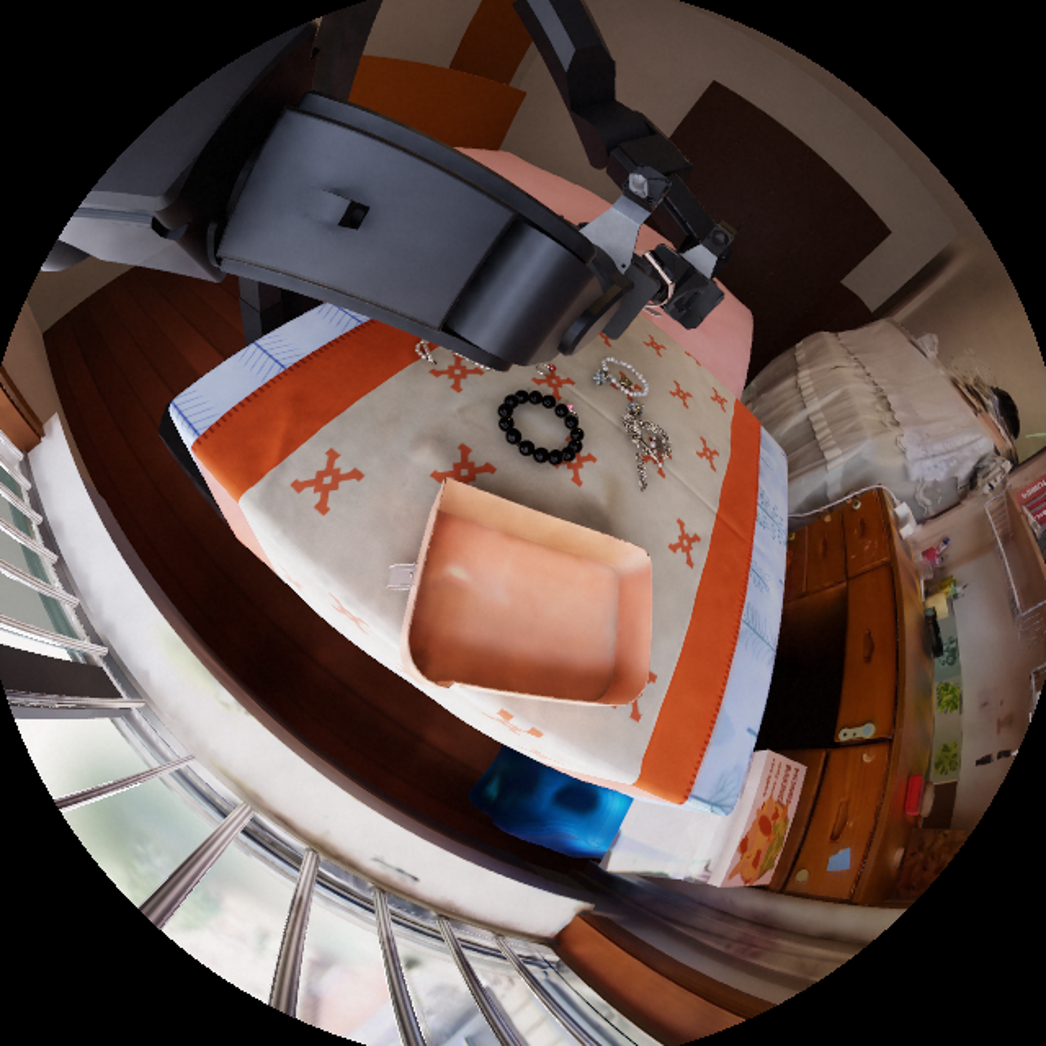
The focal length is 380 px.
Query: distance from camera to the orange-pink tray? Report lengths in millimeters.
Result: 303
Query: need width of the orange-pink tray
Report lengths in millimeters.
Result: 139
Query: I'd like to know the width of the black bead bracelet near (571, 424). Report lengths in millimeters.
Result: 90
